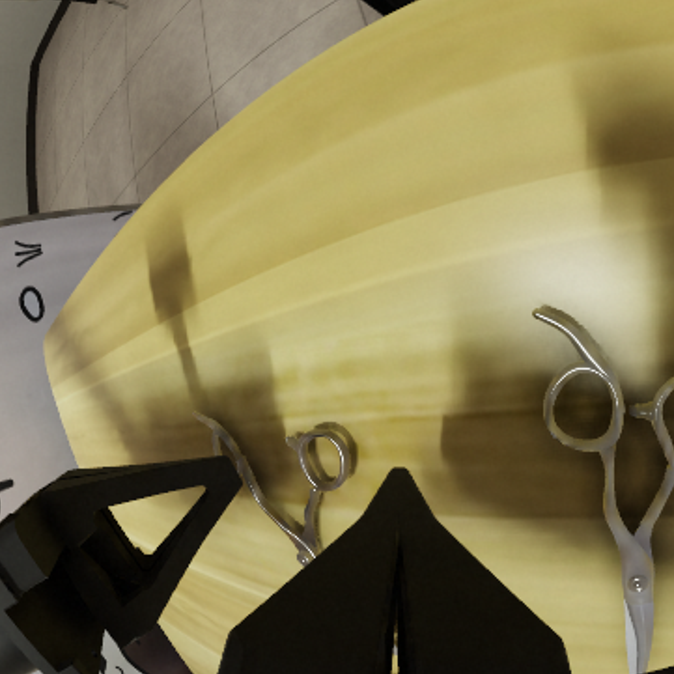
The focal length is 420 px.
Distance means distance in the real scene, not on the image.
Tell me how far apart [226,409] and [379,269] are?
114 mm

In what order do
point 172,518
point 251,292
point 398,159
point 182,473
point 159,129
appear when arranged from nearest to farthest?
1. point 398,159
2. point 182,473
3. point 251,292
4. point 172,518
5. point 159,129

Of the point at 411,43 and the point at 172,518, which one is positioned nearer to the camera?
the point at 411,43

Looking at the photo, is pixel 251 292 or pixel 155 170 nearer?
pixel 251 292

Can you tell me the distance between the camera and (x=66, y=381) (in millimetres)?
396

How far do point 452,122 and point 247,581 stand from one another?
11.07 inches

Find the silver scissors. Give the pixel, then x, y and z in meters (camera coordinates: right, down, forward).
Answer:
(643, 572), at (0.094, 0.071, 0.088)

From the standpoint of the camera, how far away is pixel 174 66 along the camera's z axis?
1380 mm

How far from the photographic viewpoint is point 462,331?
0.404ft

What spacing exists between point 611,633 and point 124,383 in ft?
1.080

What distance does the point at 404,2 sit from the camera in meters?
0.370

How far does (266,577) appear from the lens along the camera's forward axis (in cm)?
22.7

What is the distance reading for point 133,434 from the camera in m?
0.295

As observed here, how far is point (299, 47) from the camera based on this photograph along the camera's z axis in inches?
40.14

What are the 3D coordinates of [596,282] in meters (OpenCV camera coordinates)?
(0.068, -0.017, 0.096)

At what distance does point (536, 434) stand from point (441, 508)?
4.9 centimetres

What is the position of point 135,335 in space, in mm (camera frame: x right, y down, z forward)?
(-134, -6, 255)

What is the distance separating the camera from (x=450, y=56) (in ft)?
0.354
